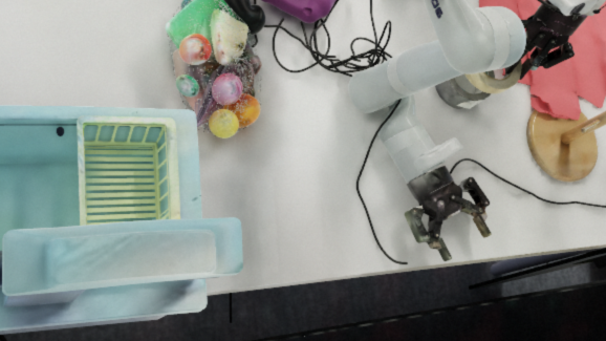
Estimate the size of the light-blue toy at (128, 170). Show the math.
Physical span ≈ 14.3 cm
Endpoints: (126, 116), (130, 218)
Apparent span = √((130 - 126)² + (218 - 116)²) = 102 px
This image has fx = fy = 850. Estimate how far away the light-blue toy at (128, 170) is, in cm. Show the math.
Distance = focal length · physical span / apparent span = 850 · 14.3 / 102 = 119.2 cm
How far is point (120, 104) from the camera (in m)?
1.287
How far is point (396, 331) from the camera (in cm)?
217.4
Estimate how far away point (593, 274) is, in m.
2.520
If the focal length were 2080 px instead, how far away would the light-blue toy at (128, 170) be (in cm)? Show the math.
Distance = focal length · physical span / apparent span = 2080 · 14.3 / 102 = 291.6 cm
